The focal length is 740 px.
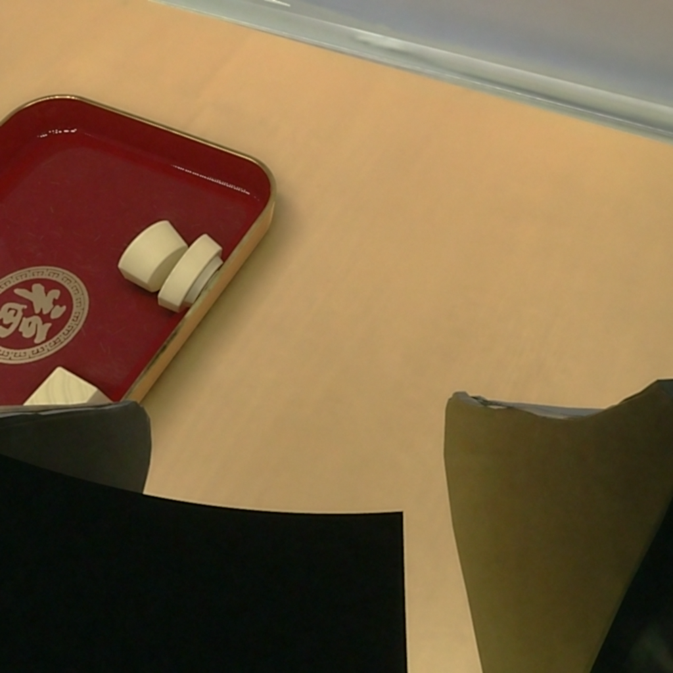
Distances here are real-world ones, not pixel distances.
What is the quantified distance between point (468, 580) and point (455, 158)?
322mm

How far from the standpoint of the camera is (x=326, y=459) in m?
0.306

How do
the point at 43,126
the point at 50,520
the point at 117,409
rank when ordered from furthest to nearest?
1. the point at 43,126
2. the point at 117,409
3. the point at 50,520

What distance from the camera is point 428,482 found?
298mm

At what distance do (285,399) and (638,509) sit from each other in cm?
27.6

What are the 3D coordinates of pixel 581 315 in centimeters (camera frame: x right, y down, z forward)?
(11.2, -0.9, 33.8)

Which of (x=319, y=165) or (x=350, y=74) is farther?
(x=350, y=74)

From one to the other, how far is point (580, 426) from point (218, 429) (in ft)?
0.876

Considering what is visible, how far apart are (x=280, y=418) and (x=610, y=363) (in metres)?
0.146

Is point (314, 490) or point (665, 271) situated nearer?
point (314, 490)

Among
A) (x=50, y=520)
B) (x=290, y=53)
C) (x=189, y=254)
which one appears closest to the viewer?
(x=50, y=520)

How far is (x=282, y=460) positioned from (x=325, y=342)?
2.37 inches

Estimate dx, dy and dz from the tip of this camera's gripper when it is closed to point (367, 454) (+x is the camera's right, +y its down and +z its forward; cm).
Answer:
(2.0, 4.1, 18.5)

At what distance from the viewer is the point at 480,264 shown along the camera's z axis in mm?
357

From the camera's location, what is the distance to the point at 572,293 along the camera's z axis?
1.131 ft

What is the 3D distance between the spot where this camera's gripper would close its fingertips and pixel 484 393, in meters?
0.211

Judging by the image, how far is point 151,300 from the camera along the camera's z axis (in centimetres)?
35.1

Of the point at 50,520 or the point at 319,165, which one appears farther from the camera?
the point at 319,165

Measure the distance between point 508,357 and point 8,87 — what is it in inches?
13.50

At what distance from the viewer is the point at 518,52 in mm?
450

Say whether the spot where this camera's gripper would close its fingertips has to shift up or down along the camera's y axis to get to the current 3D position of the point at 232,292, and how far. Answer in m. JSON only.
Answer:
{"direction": "up", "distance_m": 0.029}

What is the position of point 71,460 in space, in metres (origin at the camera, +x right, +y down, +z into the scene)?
(-0.033, 0.016, 0.093)

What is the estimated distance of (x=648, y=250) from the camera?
35.6 centimetres

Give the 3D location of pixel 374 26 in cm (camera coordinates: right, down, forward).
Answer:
(2.5, -20.4, 48.6)

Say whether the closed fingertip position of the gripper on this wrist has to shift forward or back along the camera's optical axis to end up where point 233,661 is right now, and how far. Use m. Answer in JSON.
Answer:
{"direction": "back", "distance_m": 0.099}

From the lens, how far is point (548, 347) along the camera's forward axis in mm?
330

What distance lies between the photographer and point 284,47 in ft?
1.502
